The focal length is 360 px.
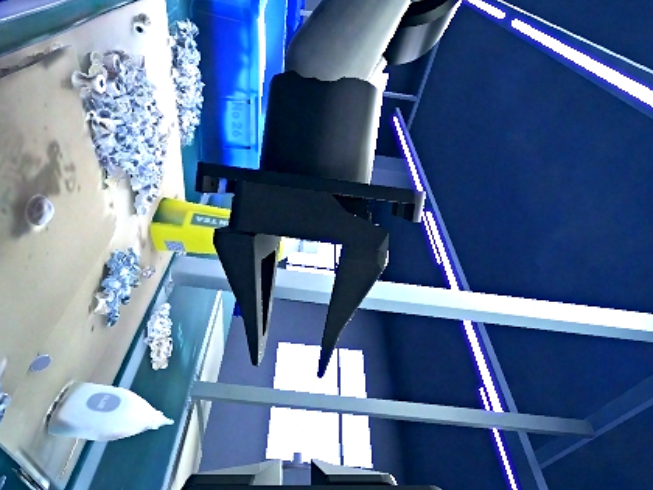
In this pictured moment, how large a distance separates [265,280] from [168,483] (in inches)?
33.72

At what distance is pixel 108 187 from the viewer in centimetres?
33.2

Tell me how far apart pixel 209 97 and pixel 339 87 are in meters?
0.551

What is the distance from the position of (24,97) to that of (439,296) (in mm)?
625

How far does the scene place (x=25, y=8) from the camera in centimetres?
22.1

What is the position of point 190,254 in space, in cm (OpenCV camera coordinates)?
(-28.1, 1.7, 73.0)

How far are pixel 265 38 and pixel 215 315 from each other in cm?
88.1

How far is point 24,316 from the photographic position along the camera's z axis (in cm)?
24.1

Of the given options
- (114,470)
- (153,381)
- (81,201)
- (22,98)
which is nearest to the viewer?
(22,98)

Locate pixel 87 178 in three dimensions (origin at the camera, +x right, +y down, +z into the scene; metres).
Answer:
(-0.202, -0.057, 0.292)

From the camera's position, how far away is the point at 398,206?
0.649ft

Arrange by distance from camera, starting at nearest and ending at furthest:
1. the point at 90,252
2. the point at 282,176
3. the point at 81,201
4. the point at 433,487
the point at 433,487
the point at 282,176
the point at 81,201
the point at 90,252

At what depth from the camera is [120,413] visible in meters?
0.316

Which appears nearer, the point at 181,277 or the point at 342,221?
the point at 342,221

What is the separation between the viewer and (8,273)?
218 mm

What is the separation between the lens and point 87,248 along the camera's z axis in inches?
12.29

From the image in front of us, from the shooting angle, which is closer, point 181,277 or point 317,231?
point 317,231

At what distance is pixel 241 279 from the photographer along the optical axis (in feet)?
0.547

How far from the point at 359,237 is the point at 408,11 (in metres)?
0.097

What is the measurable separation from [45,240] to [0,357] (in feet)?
0.260

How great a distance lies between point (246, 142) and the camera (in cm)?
69.9

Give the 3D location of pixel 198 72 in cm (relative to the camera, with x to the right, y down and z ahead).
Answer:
(-20.1, -27.0, 54.2)

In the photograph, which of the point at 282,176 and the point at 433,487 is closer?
the point at 433,487
